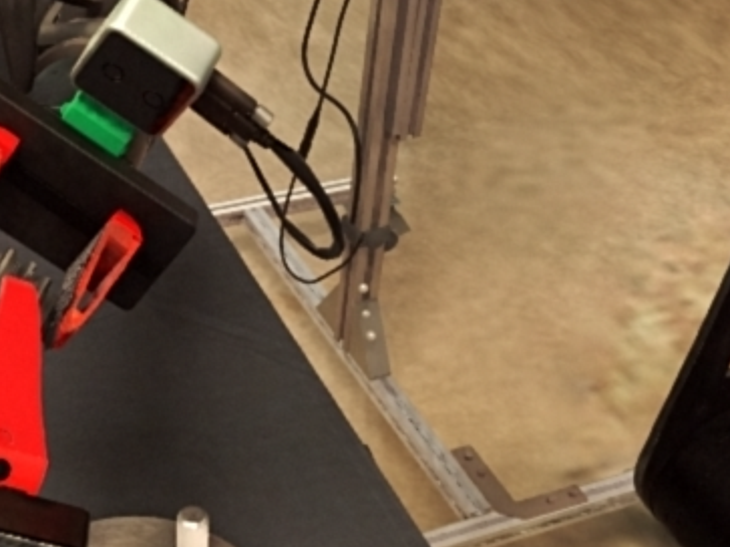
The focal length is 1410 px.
Prompt: closer one? the spot at pixel [9, 461] / the spot at pixel [485, 340]
Response: spot at pixel [9, 461]

Prompt: camera to the spot at pixel [574, 328] distance pls
(in inches) Number only.
Response: 88.4

Prompt: Please verify whether the lens is less than 10 in from the spot at pixel [73, 175]. (Y/N)
Response: N.

Prompt: How far from the spot at pixel [574, 328] is the spot at pixel [264, 535]? (in inches) Number only.
Response: 63.1

